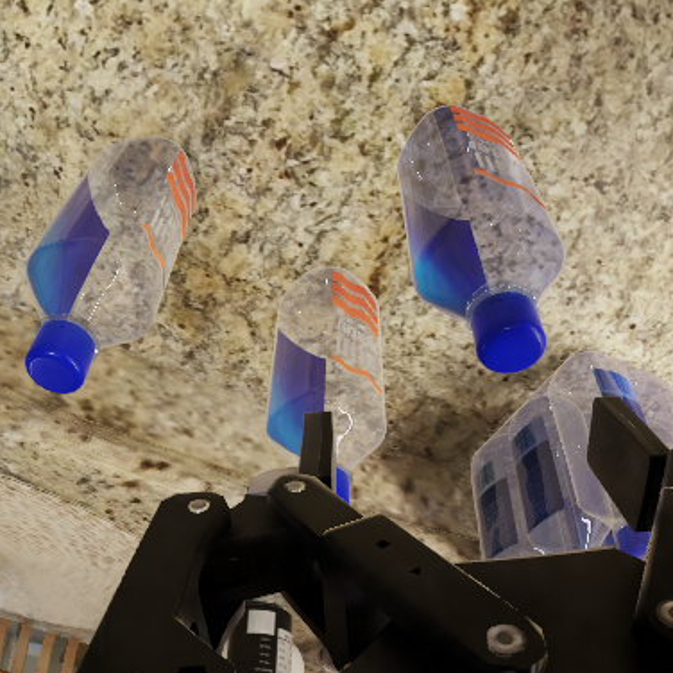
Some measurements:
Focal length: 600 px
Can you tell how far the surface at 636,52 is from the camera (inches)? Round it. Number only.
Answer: 12
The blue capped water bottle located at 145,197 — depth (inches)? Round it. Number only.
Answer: 12
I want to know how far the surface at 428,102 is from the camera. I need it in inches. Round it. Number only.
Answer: 13
